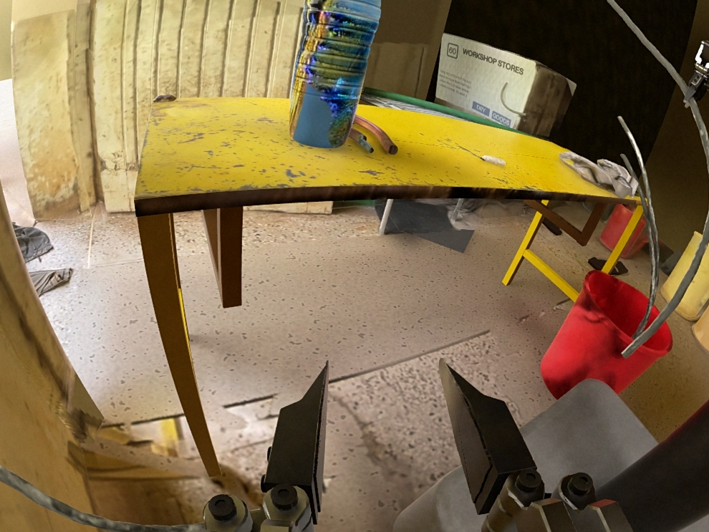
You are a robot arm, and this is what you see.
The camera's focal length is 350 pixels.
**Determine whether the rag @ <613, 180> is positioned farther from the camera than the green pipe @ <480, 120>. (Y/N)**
N

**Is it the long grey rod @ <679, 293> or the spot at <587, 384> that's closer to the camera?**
long grey rod @ <679, 293>

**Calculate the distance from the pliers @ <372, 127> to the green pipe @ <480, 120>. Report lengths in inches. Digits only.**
39.0

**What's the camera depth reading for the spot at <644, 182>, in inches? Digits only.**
27.6

